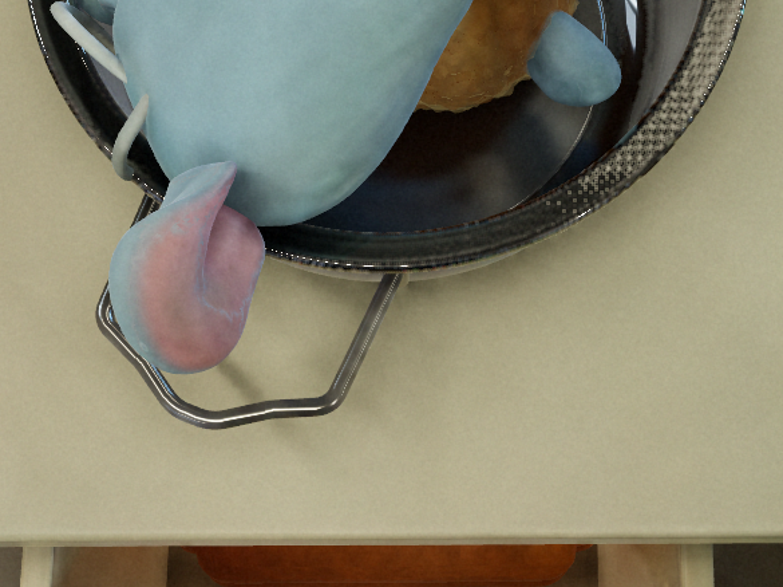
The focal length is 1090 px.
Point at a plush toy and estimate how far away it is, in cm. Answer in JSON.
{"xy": [439, 20], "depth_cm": 12.6}
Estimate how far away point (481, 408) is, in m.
0.169
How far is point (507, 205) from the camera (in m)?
0.173
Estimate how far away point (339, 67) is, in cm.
12.5
